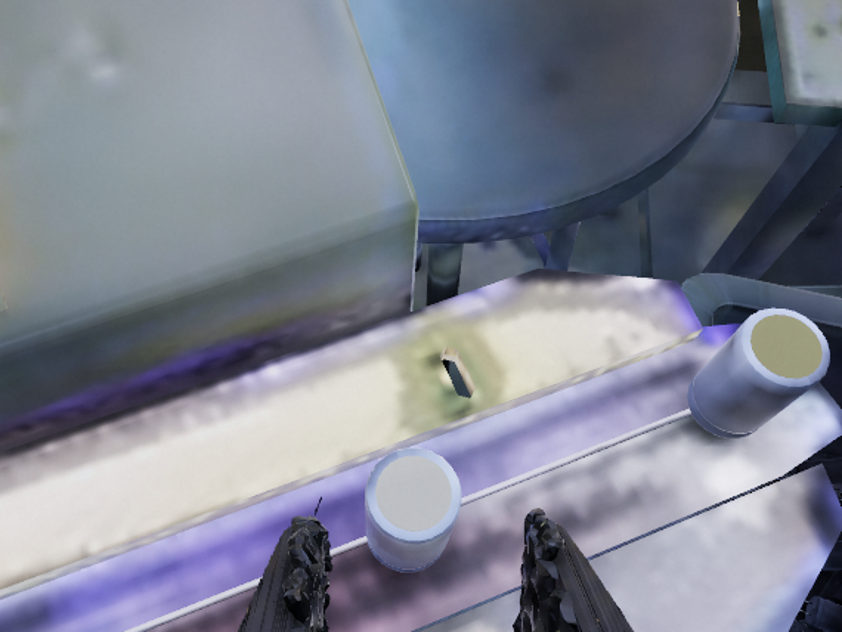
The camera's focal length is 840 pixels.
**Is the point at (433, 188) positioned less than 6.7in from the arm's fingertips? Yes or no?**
no

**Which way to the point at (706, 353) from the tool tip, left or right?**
right

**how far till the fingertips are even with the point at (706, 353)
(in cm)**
4.7cm

